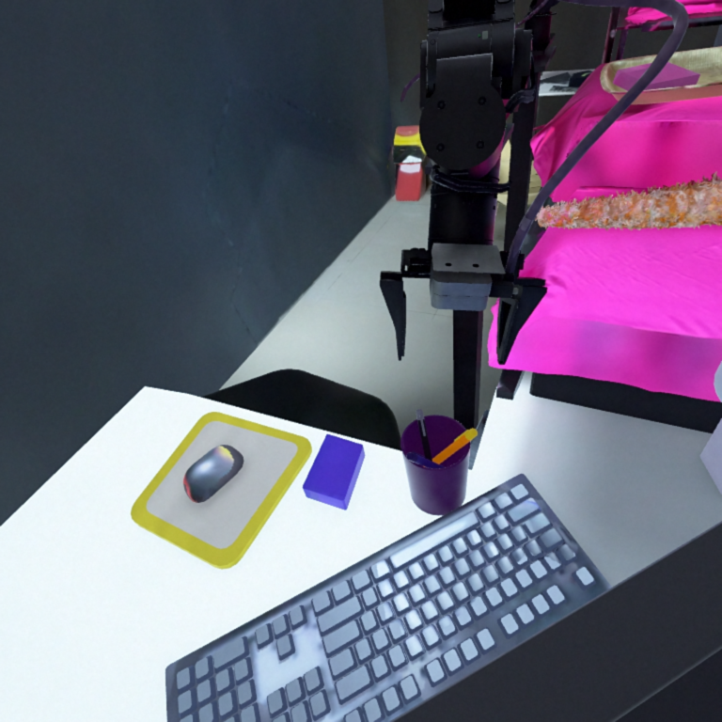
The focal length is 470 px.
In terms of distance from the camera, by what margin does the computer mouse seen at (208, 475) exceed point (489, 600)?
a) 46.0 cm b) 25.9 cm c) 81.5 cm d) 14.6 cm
d
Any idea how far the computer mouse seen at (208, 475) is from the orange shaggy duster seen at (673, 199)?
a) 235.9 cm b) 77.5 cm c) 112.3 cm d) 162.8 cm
b
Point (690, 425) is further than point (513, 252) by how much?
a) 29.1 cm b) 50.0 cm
a
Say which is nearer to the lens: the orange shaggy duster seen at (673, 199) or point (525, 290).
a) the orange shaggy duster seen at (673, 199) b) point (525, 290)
b
